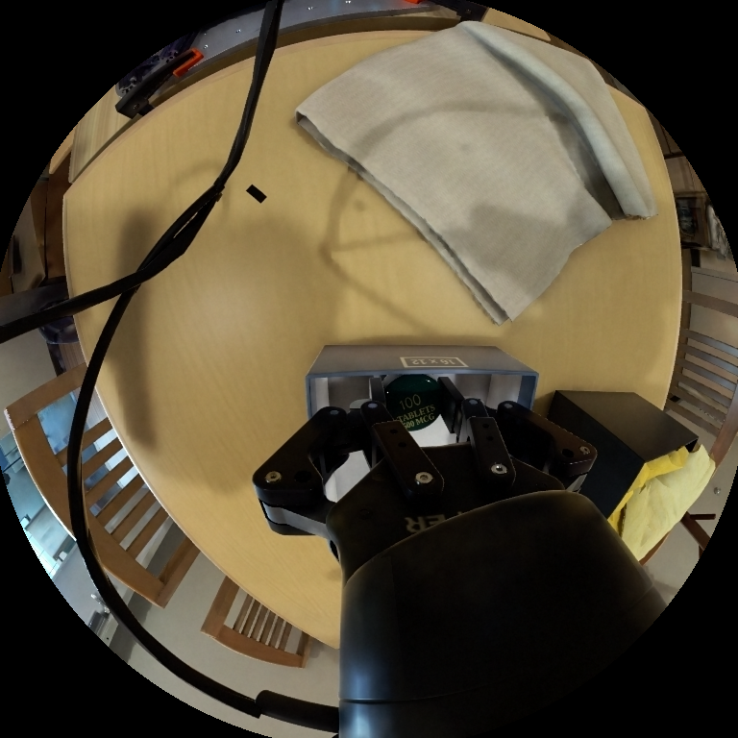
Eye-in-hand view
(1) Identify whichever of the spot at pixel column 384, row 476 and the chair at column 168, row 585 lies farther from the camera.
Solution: chair at column 168, row 585
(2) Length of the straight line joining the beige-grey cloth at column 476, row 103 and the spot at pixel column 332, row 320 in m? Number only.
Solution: 0.196
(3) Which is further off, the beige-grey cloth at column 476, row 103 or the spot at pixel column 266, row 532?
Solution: spot at pixel column 266, row 532
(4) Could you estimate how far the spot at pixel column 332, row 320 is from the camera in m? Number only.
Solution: 0.169
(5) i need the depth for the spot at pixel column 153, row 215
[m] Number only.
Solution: 0.133
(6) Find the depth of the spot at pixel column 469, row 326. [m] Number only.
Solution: 0.171
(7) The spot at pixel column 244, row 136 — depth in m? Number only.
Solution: 0.064
